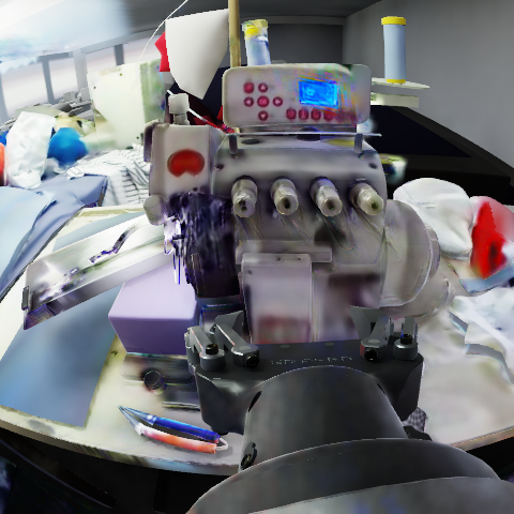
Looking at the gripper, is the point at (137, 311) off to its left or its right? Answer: left
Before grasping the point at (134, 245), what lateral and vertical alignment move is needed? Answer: 20.4 cm to the left, 3.6 cm up
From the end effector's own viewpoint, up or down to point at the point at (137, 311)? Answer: down
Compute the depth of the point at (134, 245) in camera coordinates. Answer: about 39.2 cm
